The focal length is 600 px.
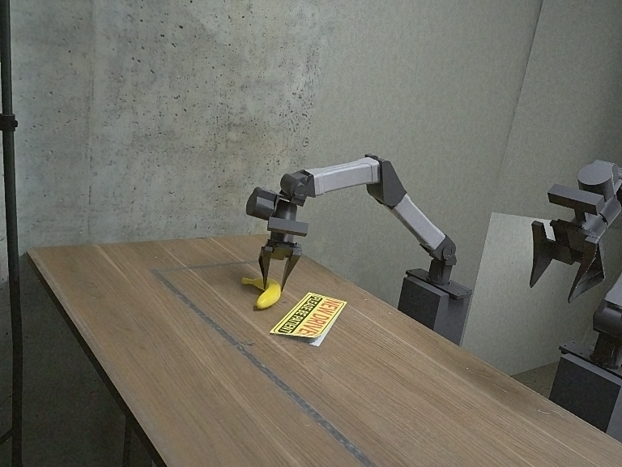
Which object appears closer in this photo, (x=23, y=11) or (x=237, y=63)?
(x=23, y=11)

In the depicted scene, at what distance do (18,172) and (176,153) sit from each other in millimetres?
410

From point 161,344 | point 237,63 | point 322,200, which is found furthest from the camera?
point 322,200

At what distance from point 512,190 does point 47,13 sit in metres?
1.981

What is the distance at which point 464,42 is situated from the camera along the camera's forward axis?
2224mm

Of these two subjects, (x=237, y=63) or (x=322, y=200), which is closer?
(x=237, y=63)

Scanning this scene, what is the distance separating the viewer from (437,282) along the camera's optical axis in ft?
5.594

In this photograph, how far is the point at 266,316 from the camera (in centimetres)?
135.1

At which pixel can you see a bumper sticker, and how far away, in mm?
[304, 320], 1350 mm

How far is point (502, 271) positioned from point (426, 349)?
5.356 ft

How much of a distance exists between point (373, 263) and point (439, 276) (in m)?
0.602

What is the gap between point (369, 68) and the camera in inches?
78.93

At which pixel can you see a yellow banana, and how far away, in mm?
(269, 295), 1387 mm

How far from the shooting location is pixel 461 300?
1.715 meters

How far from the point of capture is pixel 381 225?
2259 mm

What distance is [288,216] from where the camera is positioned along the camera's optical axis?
4.744 ft

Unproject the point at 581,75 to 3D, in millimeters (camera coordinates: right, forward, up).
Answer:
(1198, 2681, 699)

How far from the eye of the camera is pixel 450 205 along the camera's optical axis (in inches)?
96.61

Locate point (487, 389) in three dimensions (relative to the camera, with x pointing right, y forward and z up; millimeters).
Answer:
(345, 1177, -304)
